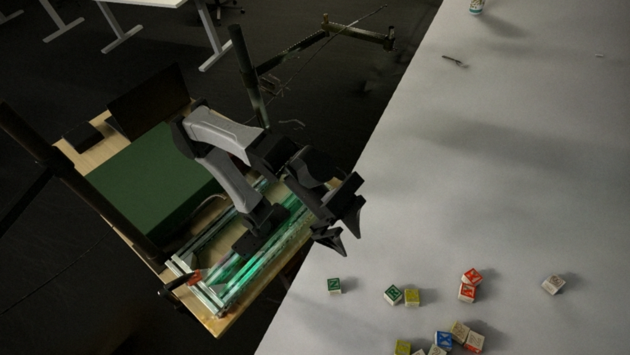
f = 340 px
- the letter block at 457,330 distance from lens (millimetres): 718
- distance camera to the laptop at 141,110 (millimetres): 1365
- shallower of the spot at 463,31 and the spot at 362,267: spot at 362,267
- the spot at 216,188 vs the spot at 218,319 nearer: spot at 218,319
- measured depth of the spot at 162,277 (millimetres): 1019
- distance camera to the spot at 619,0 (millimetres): 1485
